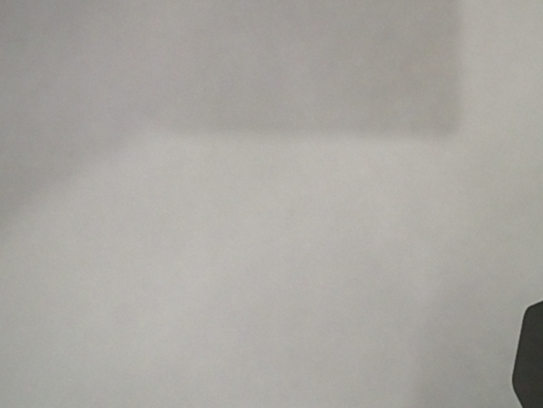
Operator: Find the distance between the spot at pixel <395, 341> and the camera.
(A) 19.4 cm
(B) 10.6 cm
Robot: (A)
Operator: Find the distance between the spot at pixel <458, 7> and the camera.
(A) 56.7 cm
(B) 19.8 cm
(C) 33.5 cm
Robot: (B)
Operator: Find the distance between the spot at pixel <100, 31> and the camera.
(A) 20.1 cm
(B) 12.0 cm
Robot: (A)
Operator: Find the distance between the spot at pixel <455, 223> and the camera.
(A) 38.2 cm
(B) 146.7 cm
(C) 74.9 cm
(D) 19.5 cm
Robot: (D)
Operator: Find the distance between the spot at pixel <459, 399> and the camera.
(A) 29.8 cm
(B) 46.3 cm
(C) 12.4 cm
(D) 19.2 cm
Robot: (D)
